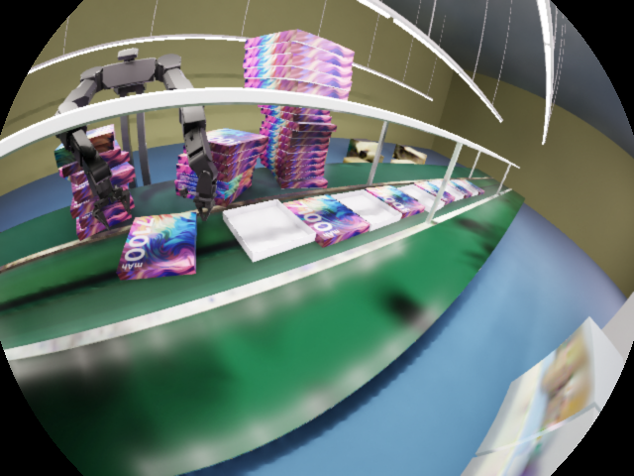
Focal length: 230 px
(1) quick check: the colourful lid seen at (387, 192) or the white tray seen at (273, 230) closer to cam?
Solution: the white tray
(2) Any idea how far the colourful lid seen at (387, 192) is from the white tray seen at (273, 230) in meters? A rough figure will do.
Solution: 0.77 m
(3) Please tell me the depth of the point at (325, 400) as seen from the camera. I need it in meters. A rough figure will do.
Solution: 0.39 m
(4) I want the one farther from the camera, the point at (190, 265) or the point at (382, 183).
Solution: the point at (382, 183)
